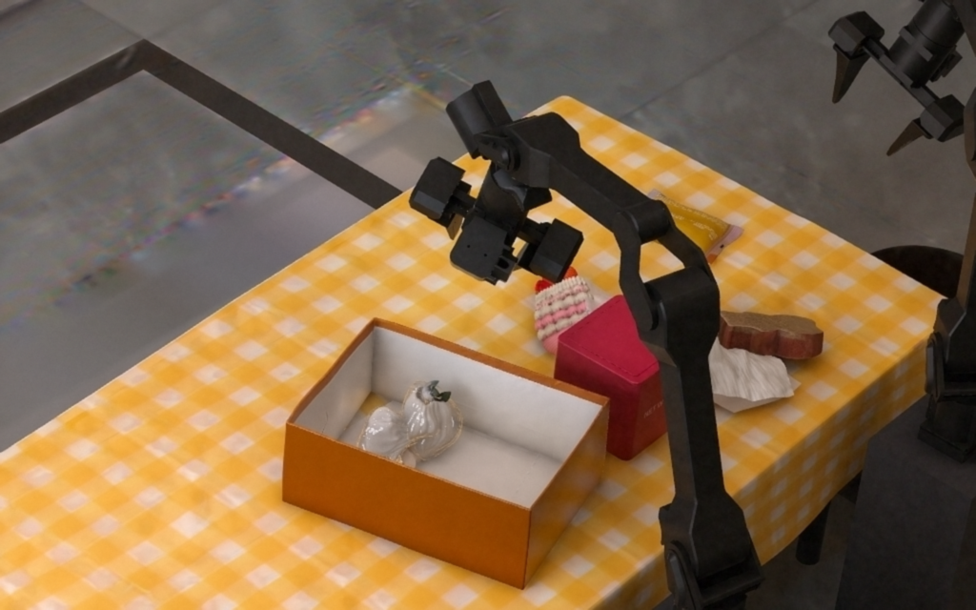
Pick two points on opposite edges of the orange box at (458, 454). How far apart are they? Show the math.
True span ≈ 32.1 cm
Endpoints: (303, 398), (585, 501)
Apparent span = √((585 - 303)² + (501 - 398)²) = 300 px
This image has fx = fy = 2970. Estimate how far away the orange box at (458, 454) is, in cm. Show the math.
Distance from the camera = focal length × true span / apparent span = 2970 × 32.1 / 300 = 317.8 cm
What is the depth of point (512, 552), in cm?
307.9
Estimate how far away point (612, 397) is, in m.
3.243
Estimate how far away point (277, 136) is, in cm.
440.8
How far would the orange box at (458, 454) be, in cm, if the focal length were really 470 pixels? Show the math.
Distance from the camera = focal length × true span / apparent span = 470 × 32.1 / 300 = 50.3 cm
